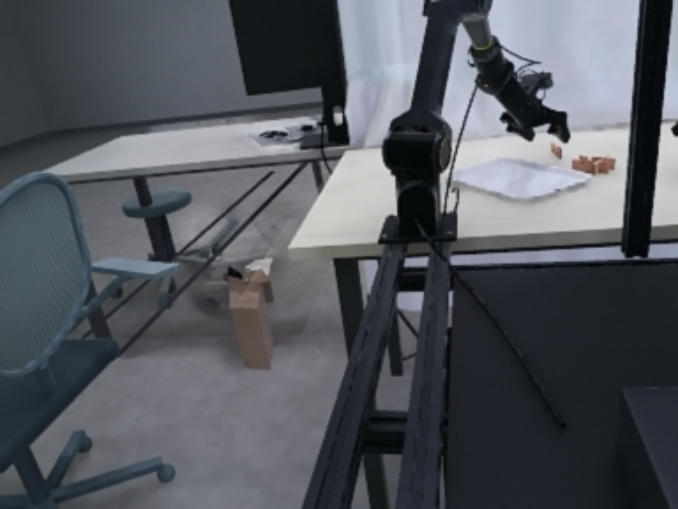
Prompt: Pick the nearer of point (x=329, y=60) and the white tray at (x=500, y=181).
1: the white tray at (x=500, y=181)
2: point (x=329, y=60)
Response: 1

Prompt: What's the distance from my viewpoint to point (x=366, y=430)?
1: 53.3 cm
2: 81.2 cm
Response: 1

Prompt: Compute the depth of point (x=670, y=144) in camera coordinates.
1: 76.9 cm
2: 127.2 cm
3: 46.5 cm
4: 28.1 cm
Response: 2

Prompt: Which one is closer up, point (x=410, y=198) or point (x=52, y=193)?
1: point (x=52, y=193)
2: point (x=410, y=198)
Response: 2

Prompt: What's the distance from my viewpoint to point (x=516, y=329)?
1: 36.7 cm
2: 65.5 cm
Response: 2

